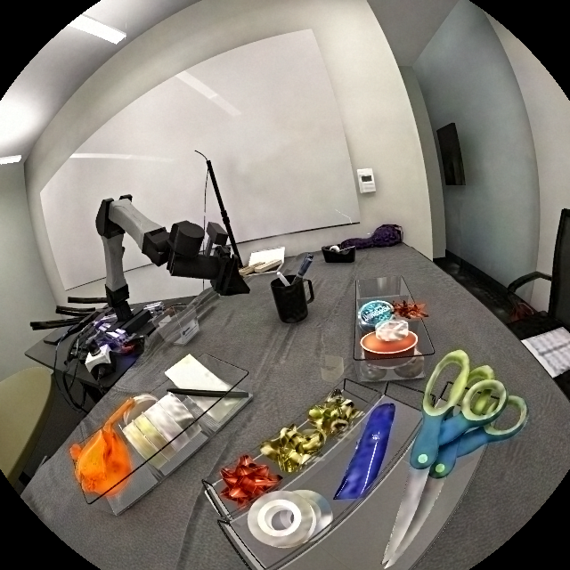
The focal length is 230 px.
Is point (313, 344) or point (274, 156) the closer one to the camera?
point (313, 344)

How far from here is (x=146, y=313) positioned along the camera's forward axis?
0.758 m

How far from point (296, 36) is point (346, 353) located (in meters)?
1.544

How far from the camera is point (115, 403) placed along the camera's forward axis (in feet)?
1.242

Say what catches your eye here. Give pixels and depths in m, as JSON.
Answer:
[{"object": "black mug", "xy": [287, 299], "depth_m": 0.555}, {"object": "gold gift bow", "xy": [297, 447], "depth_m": 0.246}, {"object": "scissors", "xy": [421, 465], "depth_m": 0.120}]

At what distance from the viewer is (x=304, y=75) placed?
0.870 m

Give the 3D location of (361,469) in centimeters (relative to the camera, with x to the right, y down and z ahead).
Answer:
(7.5, 18.3, 17.2)

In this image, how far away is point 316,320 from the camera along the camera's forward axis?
0.582 m

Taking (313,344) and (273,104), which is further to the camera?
(273,104)

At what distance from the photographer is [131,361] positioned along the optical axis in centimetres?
55.4

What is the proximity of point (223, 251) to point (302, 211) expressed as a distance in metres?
0.755

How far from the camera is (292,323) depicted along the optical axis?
0.582 m

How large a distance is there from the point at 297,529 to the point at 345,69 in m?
1.522

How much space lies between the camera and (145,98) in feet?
3.283

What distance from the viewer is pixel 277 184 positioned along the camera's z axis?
1134 mm

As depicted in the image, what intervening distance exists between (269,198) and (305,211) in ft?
0.657

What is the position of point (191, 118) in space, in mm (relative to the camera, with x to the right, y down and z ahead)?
(-547, -971, 1041)

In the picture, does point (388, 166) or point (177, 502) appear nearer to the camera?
point (177, 502)
